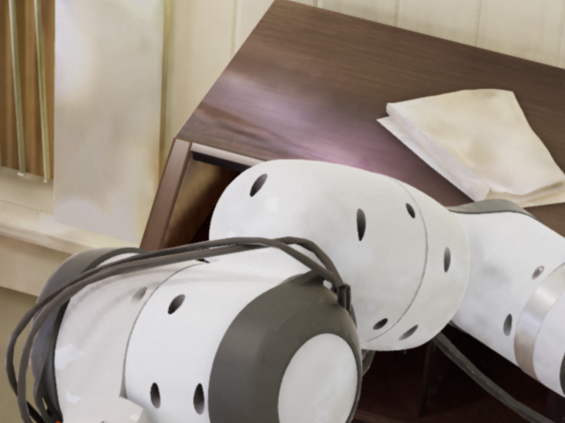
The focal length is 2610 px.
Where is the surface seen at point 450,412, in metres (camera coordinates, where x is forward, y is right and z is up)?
(2.462, 0.159, -0.191)

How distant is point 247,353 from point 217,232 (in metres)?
0.139

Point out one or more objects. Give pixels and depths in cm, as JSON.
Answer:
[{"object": "white folded paper", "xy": [470, 136], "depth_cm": 238.4}]

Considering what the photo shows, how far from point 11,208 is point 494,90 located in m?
0.651

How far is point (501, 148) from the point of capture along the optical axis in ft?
7.787

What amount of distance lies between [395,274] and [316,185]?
0.255ft

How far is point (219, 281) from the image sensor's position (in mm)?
1504

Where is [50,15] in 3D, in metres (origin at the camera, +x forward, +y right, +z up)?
(2.782, -0.246, 0.208)

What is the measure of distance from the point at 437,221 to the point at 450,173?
28.14 inches

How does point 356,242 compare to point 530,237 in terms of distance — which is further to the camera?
point 530,237

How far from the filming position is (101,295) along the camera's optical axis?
1531 millimetres

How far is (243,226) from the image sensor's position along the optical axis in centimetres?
155.5

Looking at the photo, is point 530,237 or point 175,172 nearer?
point 530,237

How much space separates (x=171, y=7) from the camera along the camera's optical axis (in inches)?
104.36

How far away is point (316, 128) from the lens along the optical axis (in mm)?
2388

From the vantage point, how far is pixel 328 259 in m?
1.492

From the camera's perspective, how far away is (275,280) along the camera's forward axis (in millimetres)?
1504

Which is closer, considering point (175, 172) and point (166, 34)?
point (175, 172)
